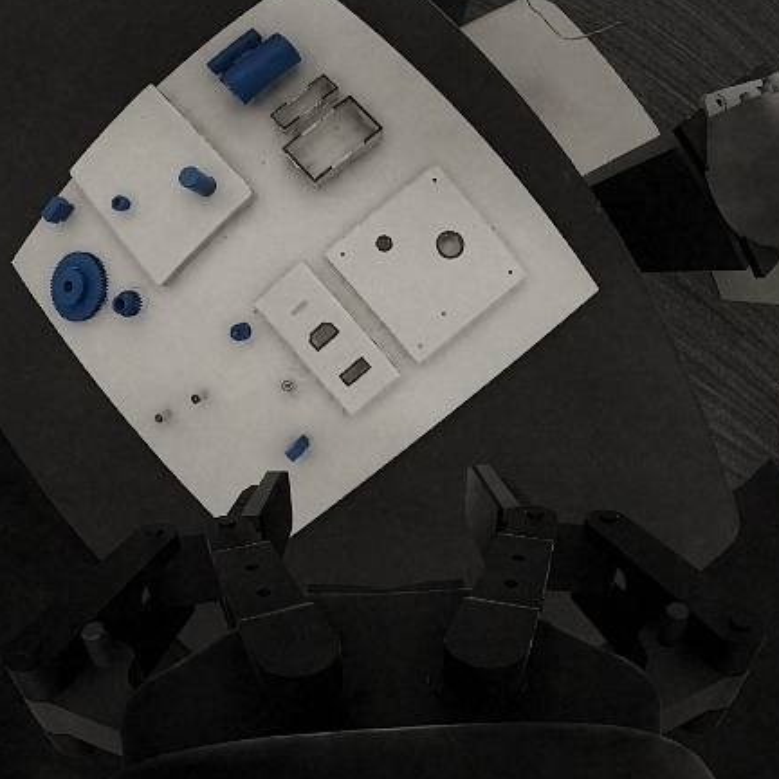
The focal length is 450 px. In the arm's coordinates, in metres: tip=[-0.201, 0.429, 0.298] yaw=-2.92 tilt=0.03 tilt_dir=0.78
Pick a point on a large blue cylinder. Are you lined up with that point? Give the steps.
Large blue cylinder: pixel (249, 67)
Spot straight below the gripper: (379, 384)
Offset right in the image ≈ -0.090 m
Offset up in the image ≈ 0.252 m
Image right, in the arm's axes = (cos(yaw), sin(yaw)) = (cos(-2.92), sin(-2.92)) = (-0.976, -0.220)
Image up, in the arm's axes = (-sin(yaw), cos(yaw)) = (0.220, -0.976)
Move = offset right × image right + offset up × image up = -0.090 × (-0.976, -0.220) + 0.252 × (0.220, -0.976) = (0.143, -0.226) m
New position = tip + move = (-0.201, 0.429) + (0.143, -0.226) = (-0.058, 0.203) m
Length of the move = √(0.143² + (-0.226)²) = 0.267 m
Lined up (within 0.02 m)? 0.267 ≥ 0.02, so no
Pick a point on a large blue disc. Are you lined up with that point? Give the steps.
Large blue disc: pixel (87, 276)
Spot straight below the gripper: (379, 384)
Offset right in the image ≈ -0.247 m
Offset up in the image ≈ 0.104 m
Image right, in the arm's axes = (cos(yaw), sin(yaw)) = (cos(-2.92), sin(-2.92)) = (-0.976, -0.220)
Image up, in the arm's axes = (-sin(yaw), cos(yaw)) = (0.220, -0.976)
Move = offset right × image right + offset up × image up = -0.247 × (-0.976, -0.220) + 0.104 × (0.220, -0.976) = (0.264, -0.047) m
New position = tip + move = (-0.201, 0.429) + (0.264, -0.047) = (0.063, 0.382) m
Length of the move = √(0.264² + (-0.047)²) = 0.268 m
Lined up (within 0.02 m)? 0.268 ≥ 0.02, so no
